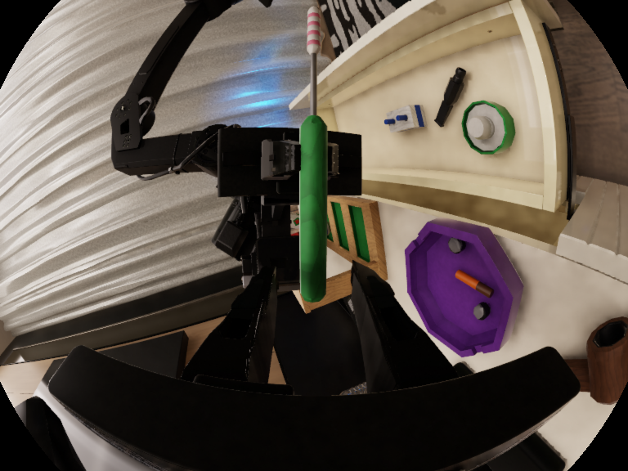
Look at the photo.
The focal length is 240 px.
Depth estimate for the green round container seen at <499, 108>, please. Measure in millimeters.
Around 180 mm
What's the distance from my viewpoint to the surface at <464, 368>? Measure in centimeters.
Around 21.5 cm
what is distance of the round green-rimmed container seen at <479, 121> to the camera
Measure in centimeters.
Around 19.4 cm
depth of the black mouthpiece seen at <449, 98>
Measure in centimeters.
Around 24.3 cm
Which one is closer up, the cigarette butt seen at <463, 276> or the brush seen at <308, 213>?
The brush
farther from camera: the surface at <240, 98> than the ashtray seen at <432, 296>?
Yes
